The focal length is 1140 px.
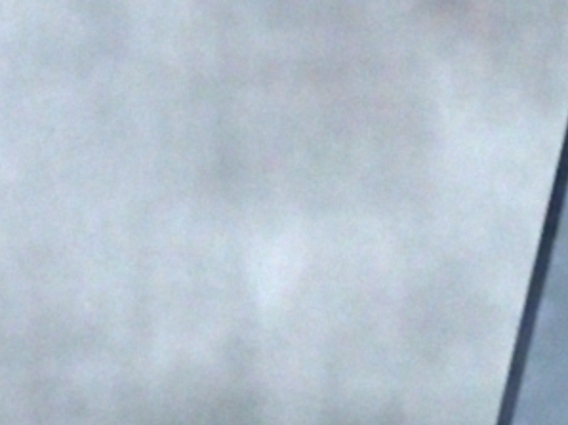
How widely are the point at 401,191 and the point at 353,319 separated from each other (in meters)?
0.013

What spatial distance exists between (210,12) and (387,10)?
0.017 m

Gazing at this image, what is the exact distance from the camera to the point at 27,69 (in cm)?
10.0

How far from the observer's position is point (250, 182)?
0.106 m

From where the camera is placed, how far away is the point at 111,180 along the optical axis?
0.103m

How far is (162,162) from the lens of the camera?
104 mm

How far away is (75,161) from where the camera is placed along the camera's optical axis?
10.2 centimetres

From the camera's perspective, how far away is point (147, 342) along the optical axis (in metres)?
0.105

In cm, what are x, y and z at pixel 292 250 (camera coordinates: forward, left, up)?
(10.8, -0.1, -0.4)

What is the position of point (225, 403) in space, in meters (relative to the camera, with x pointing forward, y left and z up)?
(0.108, 0.006, -0.018)

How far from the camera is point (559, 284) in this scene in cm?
11.5

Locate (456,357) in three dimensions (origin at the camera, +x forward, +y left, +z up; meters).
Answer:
(0.113, -0.017, -0.014)

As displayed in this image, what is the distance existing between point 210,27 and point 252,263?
0.022 metres

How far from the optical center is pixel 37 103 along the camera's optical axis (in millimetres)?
100

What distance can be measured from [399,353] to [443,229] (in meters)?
0.013

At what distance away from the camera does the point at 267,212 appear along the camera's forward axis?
0.107 m
